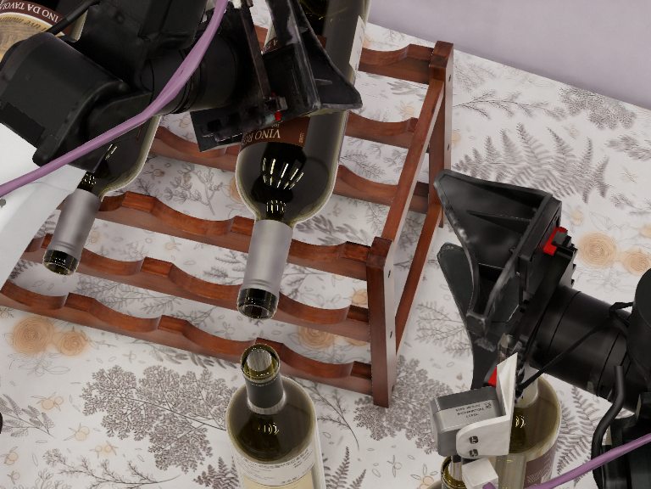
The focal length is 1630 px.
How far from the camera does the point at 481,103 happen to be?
1.71m

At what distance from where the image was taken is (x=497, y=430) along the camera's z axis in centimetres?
99.0

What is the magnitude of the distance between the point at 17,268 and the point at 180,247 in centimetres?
16.5

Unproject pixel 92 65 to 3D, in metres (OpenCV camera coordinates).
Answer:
(-0.150, -0.115, 1.052)

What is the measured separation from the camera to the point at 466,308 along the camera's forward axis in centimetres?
111.2

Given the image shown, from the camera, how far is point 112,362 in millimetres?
1582

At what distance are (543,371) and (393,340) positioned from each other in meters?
0.46

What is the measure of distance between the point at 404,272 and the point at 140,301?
26.4cm

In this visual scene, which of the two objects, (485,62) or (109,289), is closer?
(109,289)

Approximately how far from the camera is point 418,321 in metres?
1.59

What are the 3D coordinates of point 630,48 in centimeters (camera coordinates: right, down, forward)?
(31.1, -19.9, 166.0)

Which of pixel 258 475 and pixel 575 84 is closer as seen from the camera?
pixel 258 475

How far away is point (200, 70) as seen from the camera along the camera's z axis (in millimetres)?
1135

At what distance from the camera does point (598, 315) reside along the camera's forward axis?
1020 millimetres

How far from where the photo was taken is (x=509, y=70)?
173.3cm

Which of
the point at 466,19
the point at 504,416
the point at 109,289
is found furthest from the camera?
the point at 466,19

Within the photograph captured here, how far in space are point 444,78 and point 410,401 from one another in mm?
319
